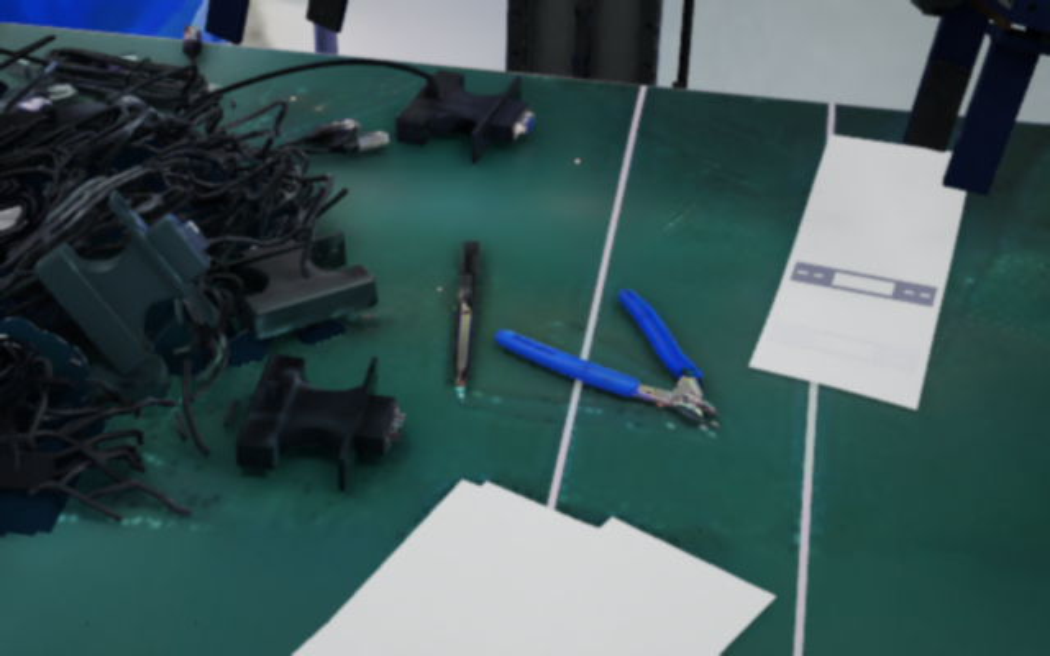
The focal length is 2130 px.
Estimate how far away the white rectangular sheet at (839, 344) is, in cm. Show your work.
True span ≈ 8.5 cm
Edge pixels: (771, 329), (918, 362)
Apparent span = sqrt((918 - 771)^2 + (362 - 329)^2) = 151 px
Distance = focal length * true span / apparent span = 2130 * 8.5 / 151 = 119.9 cm
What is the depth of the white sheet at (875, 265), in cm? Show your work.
True span ≈ 9.3 cm
Edge pixels: (794, 245), (944, 283)
Apparent span = sqrt((944 - 794)^2 + (283 - 245)^2) = 155 px
Distance = focal length * true span / apparent span = 2130 * 9.3 / 155 = 127.8 cm
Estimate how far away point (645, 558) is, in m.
1.04
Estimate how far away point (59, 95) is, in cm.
140.2
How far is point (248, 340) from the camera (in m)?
1.18
